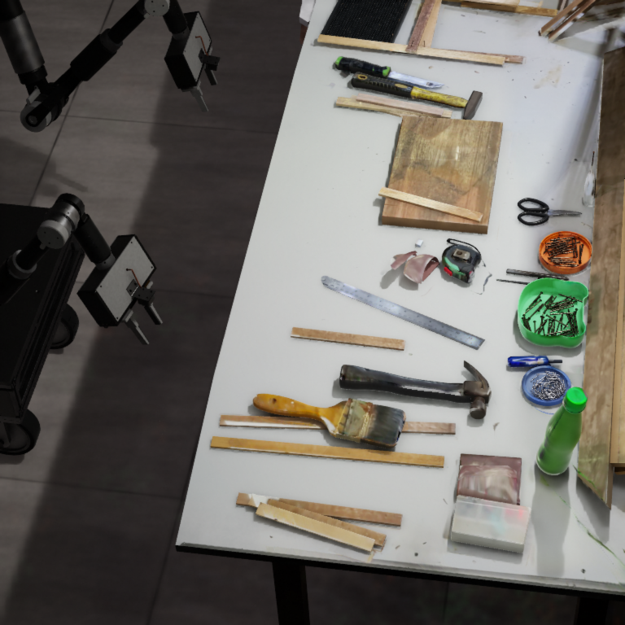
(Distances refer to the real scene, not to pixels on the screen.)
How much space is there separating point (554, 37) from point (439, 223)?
0.59 metres

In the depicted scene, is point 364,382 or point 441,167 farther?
point 441,167

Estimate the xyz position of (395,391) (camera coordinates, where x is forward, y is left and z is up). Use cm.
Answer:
(265.1, -14.0, -13.3)

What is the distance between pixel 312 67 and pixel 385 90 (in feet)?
0.57

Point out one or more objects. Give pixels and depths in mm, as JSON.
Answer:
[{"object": "long timber plank", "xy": [604, 341], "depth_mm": 2666}, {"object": "thick brown board", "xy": [444, 154], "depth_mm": 3020}, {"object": "pale pink wood strip", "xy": [371, 98], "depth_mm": 3146}, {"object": "black tape measure", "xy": [456, 260], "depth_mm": 2826}, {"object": "paint brush", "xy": [382, 433], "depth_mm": 2584}]

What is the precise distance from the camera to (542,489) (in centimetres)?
252.5

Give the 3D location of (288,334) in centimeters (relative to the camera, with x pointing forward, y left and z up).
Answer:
(276.5, 4.2, -3.9)

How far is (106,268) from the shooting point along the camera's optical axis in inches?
109.74

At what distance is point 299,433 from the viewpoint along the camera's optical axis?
262.0 centimetres

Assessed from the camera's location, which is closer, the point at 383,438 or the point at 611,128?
the point at 383,438

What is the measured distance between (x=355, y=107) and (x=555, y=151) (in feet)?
1.34

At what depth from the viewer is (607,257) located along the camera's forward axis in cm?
279.7

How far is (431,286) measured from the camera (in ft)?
9.27

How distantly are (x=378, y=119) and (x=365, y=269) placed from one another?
40.9 centimetres

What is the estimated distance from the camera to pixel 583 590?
94.43 inches

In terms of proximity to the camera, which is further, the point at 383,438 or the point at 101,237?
the point at 101,237

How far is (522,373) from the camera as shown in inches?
105.67

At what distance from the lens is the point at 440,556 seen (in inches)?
96.45
